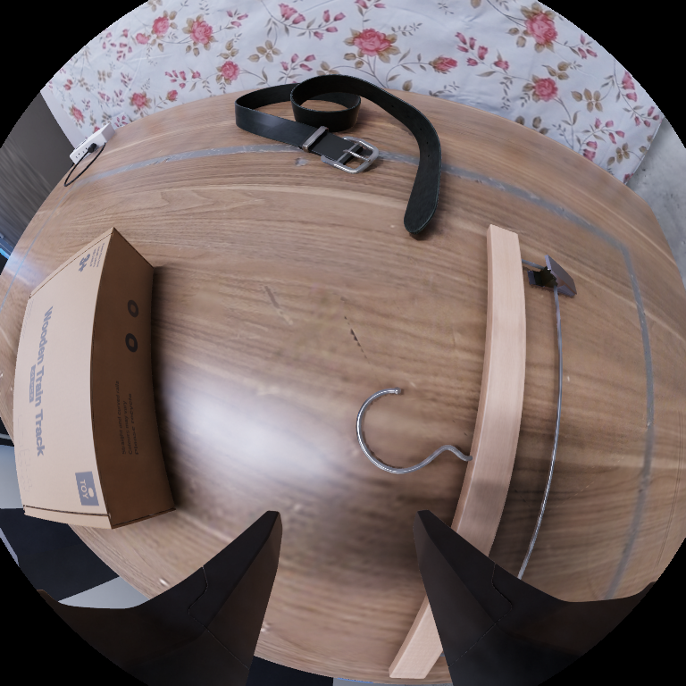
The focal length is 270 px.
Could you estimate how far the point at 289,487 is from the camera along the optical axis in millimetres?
145

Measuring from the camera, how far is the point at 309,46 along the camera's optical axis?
268 millimetres

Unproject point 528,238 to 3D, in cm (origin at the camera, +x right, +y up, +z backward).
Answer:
(17.2, 9.7, -19.9)

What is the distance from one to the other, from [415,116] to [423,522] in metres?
0.346

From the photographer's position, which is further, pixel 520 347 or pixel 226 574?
pixel 520 347

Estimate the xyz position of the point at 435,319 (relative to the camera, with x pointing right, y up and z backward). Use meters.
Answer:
(0.062, 0.016, -0.176)

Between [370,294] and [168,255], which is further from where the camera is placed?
[168,255]

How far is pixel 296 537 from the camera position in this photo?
0.439 ft

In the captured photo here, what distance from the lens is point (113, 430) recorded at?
112 mm

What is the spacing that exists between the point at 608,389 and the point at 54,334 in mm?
438

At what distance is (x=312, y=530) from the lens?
0.135 metres

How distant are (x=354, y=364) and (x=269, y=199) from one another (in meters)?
0.173

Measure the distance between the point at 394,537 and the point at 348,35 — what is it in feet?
2.092

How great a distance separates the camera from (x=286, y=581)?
0.402 ft

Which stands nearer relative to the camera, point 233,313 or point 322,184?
point 233,313

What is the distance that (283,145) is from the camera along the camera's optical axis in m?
0.255

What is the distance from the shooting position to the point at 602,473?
128 millimetres
